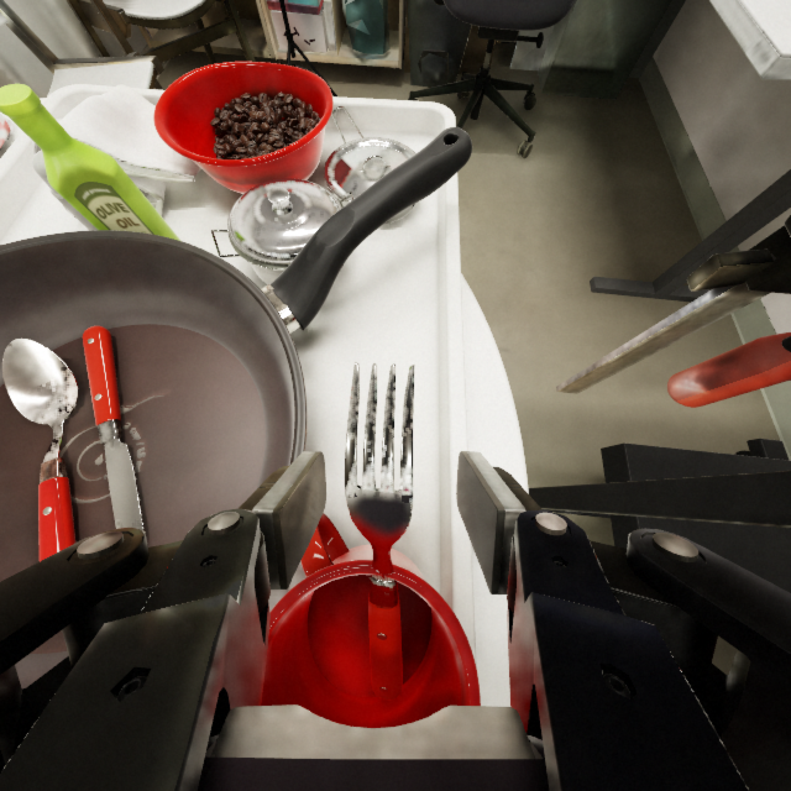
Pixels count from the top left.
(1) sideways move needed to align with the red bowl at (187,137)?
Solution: Estimate: 8 inches left.
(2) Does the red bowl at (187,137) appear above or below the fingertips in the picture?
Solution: The red bowl at (187,137) appears above the fingertips in the picture.
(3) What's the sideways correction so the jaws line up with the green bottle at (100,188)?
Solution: 8 inches left, more or less.
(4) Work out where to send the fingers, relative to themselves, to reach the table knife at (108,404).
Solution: It's 8 inches left, 0 inches up and 4 inches forward.
